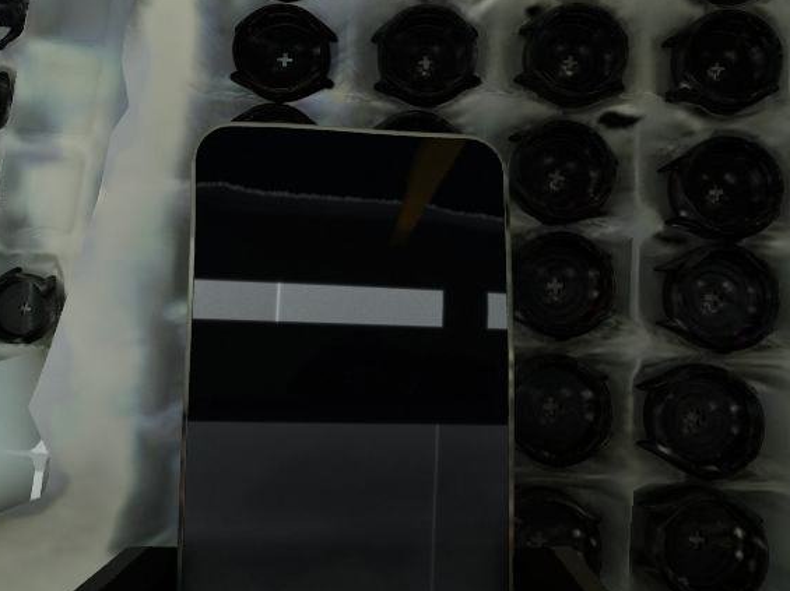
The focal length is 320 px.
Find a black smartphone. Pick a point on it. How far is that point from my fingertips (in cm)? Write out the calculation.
Where the fingertips would meet: at (351, 572), depth ~ 7.6 cm
Black smartphone: at (369, 521), depth ~ 6.8 cm
Forward = object depth - fingertip depth = 6.8 - 7.6 = -0.8 cm
Right of the fingertips ~ 0.5 cm
Down from the fingertips ~ -1.8 cm
Distance = sqrt(forward**2 + right**2 + down**2) = sqrt((-0.8)**2 + 0.5**2 + (-1.8)**2) = 2.0 cm
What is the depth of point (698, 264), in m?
0.142
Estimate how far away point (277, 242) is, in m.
0.071
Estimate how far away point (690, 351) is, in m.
0.135
